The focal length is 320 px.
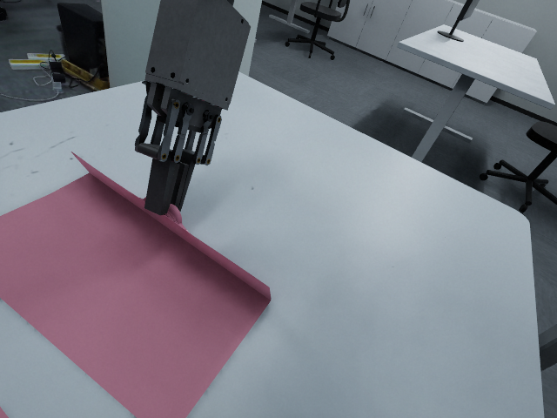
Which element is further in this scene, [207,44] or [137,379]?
[207,44]

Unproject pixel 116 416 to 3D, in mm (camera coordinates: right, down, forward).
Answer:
(-127, 163, 252)

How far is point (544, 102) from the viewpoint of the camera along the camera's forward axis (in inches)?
60.06

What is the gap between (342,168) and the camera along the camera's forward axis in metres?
0.61

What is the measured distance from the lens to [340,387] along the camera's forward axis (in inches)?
12.25

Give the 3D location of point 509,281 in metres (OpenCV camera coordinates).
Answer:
(0.350, 0.110, 0.487)

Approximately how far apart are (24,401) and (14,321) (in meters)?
0.07

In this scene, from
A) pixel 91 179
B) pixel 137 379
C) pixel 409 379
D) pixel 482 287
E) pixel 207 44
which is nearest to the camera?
pixel 137 379

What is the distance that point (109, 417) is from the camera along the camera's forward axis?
0.25m

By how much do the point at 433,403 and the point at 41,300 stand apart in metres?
0.39

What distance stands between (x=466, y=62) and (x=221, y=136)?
1750 millimetres

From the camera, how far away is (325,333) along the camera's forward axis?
1.147 ft

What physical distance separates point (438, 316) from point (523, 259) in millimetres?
255

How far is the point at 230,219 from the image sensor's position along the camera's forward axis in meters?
0.44

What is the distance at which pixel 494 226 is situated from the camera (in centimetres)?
59.2

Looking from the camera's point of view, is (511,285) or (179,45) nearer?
(179,45)

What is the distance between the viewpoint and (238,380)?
29.3 centimetres
